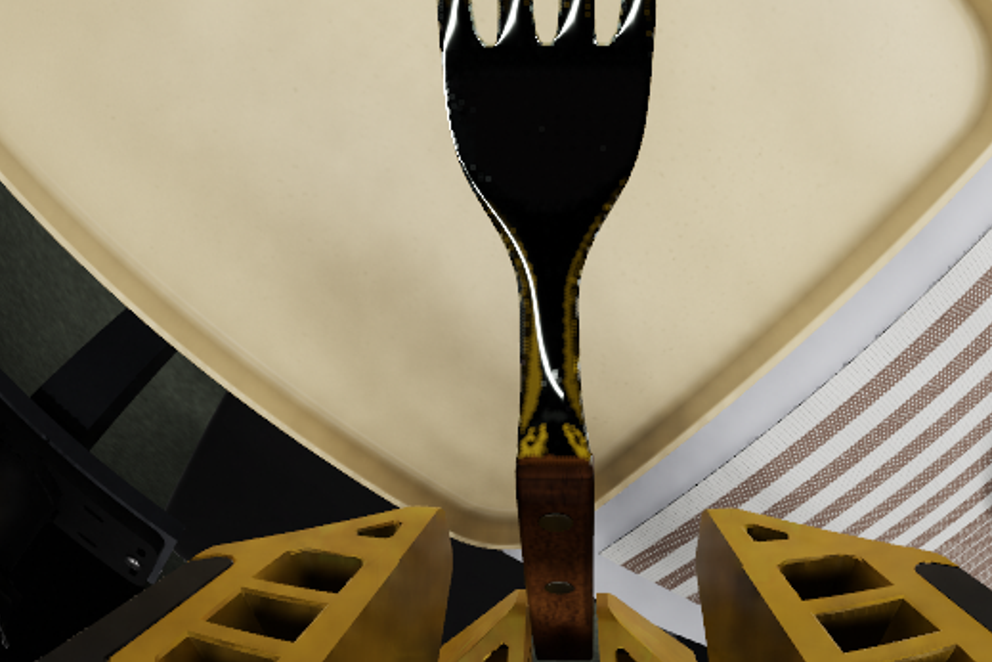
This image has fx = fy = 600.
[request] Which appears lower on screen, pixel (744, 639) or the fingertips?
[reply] pixel (744, 639)
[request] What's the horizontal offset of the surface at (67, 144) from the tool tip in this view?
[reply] left 0.184 meters
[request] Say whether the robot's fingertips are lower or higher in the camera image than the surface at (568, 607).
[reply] higher
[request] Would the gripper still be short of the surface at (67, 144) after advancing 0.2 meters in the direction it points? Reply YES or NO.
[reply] NO
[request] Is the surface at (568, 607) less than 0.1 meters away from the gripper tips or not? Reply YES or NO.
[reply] YES
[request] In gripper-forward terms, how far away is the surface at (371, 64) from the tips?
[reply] 0.096 meters
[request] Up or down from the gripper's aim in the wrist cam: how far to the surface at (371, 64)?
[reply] up 0.069 meters
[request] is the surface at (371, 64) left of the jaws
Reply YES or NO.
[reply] YES
